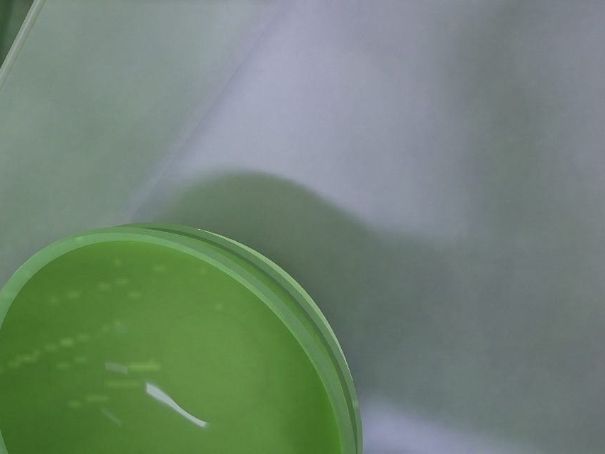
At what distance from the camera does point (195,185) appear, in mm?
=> I'd say 167 mm.
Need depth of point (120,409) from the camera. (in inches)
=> It's roughly 6.1 in from the lens.
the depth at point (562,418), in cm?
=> I'd say 14.4 cm.
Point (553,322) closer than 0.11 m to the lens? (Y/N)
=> N
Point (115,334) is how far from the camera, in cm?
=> About 15.2 cm from the camera.
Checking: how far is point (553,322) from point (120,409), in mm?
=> Estimated: 163 mm.
